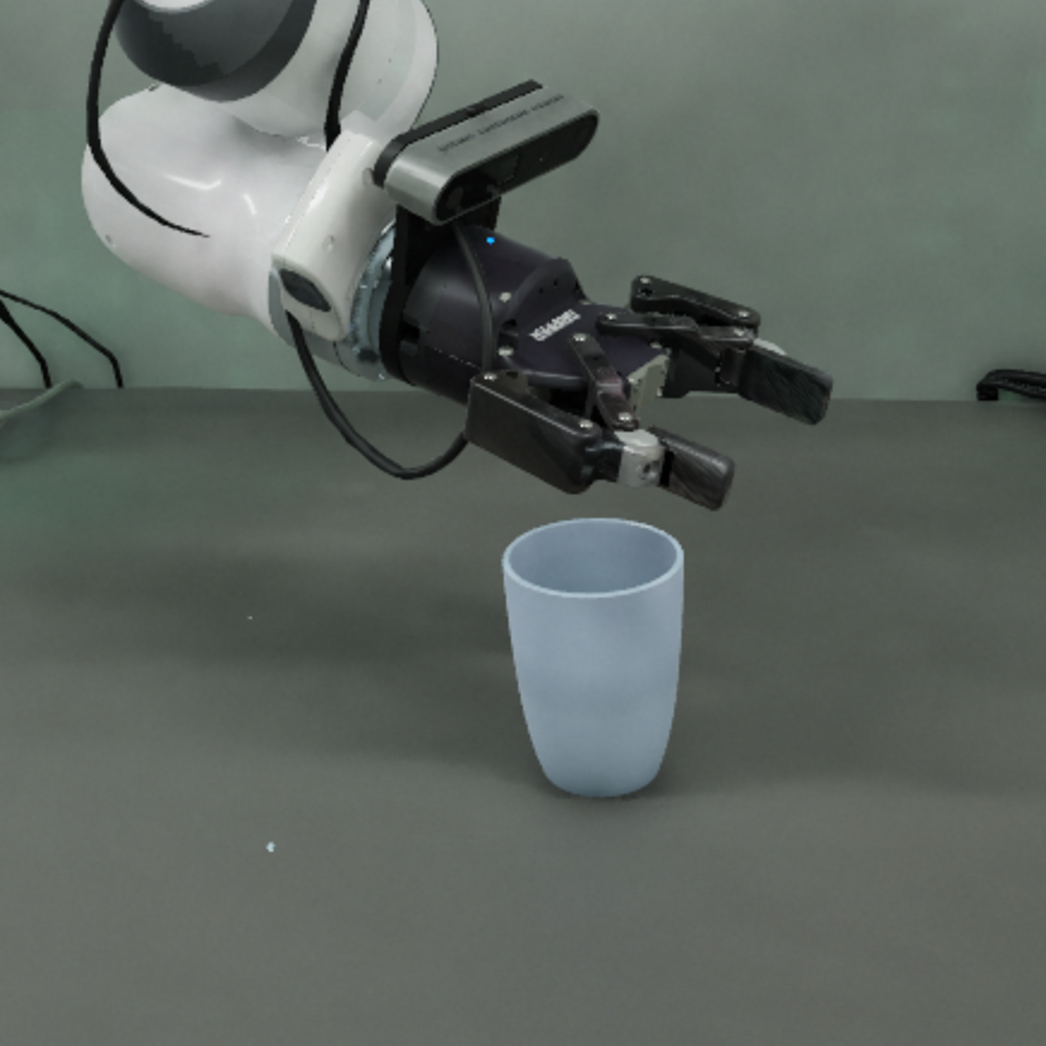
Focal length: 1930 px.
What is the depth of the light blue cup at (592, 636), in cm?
85.0
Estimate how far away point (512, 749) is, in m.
0.89
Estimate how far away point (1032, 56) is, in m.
1.17
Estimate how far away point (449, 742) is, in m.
0.90
